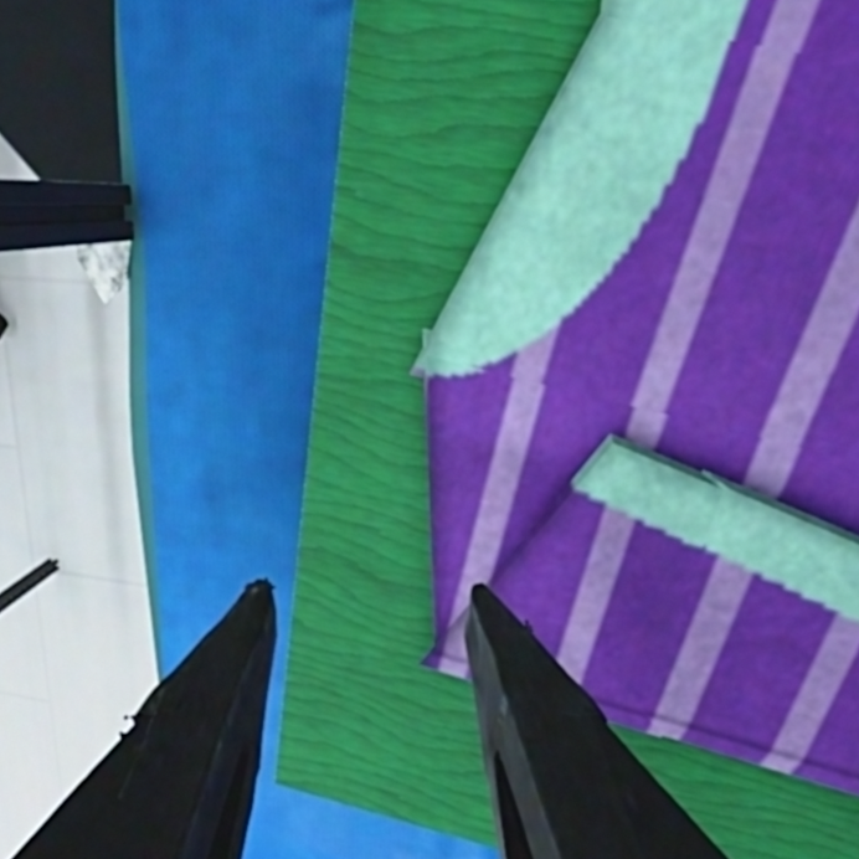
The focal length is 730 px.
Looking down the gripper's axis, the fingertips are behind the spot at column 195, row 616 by 4.1 inches.
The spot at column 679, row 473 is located 3.0 inches from the end effector's fingertips.
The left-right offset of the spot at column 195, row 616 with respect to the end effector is 2.9 inches left.
